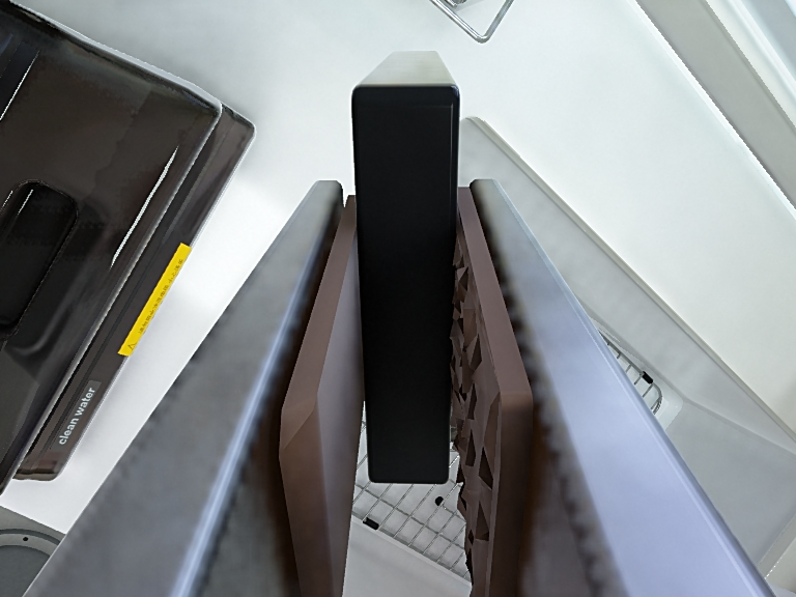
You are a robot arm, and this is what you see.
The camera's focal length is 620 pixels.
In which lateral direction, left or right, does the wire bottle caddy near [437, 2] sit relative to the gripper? Hmm, right.
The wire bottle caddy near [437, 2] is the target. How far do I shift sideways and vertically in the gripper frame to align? It's 0.6 in right and 1.2 in up.
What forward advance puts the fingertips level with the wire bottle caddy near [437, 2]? About 11.7 in, forward only.
